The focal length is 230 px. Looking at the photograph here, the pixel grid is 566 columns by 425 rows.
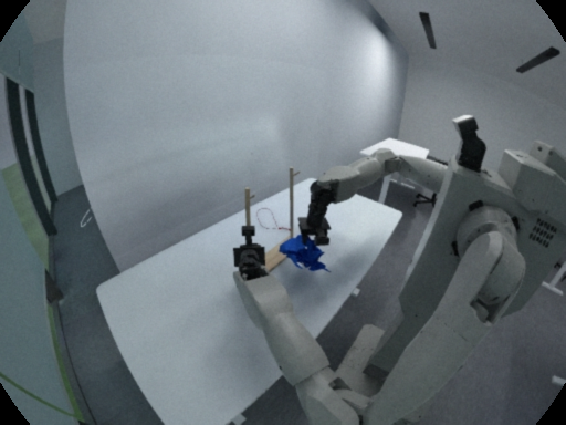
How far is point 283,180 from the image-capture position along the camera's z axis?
7.258 ft

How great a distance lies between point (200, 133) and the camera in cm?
129.6

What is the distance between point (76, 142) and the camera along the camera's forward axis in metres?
0.72

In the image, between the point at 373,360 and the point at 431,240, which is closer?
the point at 431,240

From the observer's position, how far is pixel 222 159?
1523 mm

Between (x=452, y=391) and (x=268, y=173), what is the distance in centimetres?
226.7

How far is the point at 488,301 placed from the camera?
0.888 ft

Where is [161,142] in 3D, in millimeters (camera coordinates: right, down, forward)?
(-680, -394, 1111)

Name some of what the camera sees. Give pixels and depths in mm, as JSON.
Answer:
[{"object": "blue towel", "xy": [311, 258], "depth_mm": 789}]

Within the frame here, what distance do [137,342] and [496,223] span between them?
3.388ft

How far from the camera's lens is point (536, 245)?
0.932 ft

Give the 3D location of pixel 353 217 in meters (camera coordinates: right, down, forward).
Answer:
(0.411, 0.029, 1.288)

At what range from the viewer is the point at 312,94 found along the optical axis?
205.6 cm

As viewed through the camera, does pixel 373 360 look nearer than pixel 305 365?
No

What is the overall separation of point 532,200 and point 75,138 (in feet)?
5.17

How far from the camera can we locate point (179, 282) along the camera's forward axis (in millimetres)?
815

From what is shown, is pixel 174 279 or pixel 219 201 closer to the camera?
pixel 174 279

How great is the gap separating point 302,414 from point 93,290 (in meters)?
1.92
